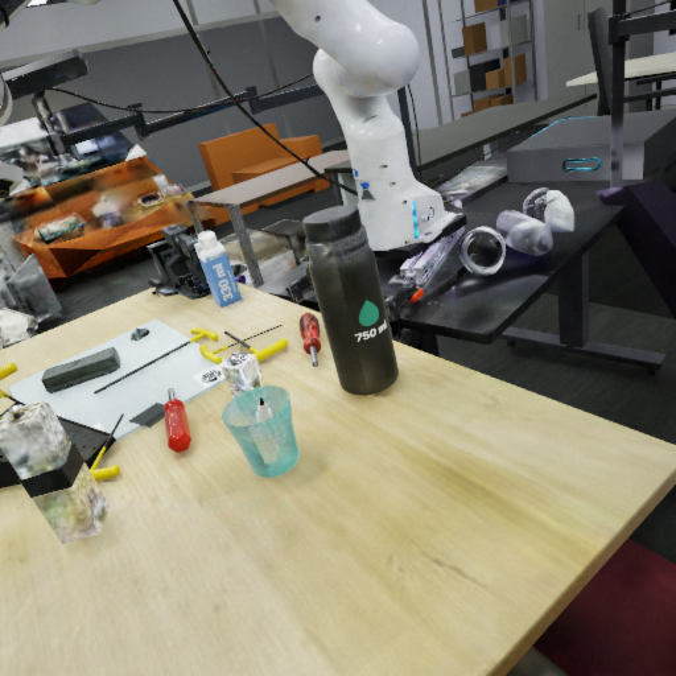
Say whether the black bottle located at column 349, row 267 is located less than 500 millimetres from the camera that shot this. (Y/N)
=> N
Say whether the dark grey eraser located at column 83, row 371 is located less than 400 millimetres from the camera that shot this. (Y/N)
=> N
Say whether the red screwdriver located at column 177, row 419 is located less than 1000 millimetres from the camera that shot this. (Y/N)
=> Y
